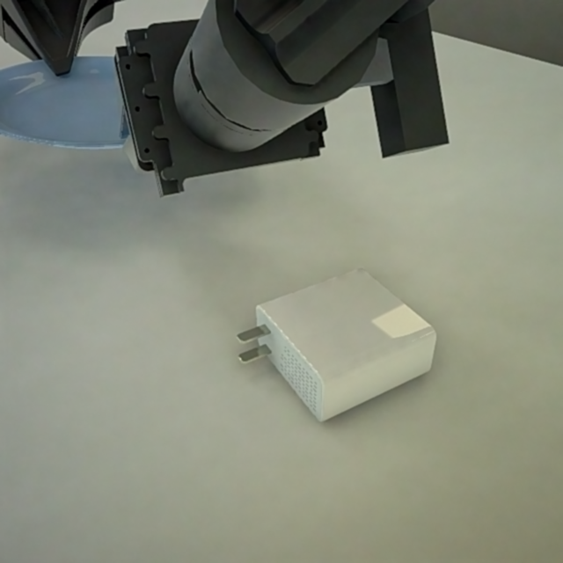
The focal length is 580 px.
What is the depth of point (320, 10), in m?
0.18
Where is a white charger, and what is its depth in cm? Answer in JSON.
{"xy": [376, 349], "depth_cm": 24.5}
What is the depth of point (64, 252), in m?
0.36
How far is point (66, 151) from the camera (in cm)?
48.5
